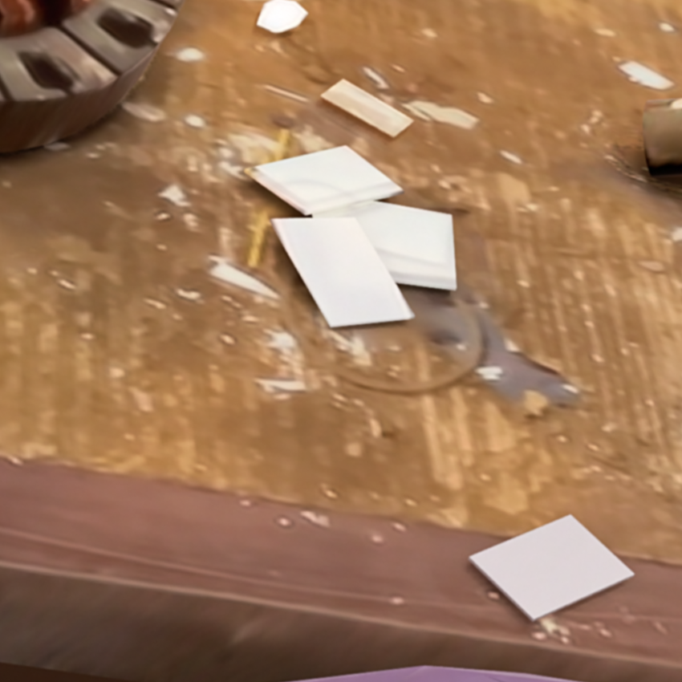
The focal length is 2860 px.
(1) Tell me how far it is between the cream offcut scrap @ (346, 101) and the point at (113, 6).
Solution: 5.3 centimeters
(2) Determine whether the cream offcut scrap @ (346, 101) is positioned at a distance of less than 100 centimeters from the camera.
Solution: Yes
(3) Based on this photo, what's the distance between the point at (377, 279) and the point at (445, 257)?
Solution: 2.0 centimeters
(4) In this photo, does the point at (113, 6) lie less than 26 centimeters from the point the shot was taken from?
Solution: No
(5) How far away does the point at (377, 279) sit from the point where this was shot?
Solution: 52.8 centimeters
(6) From the viewpoint of this shot, is the point at (290, 173) under 120 centimeters away?
Solution: Yes
(7) Depth-wise, which is further back, the point at (481, 560) or the point at (352, 92)?
Solution: The point at (352, 92)
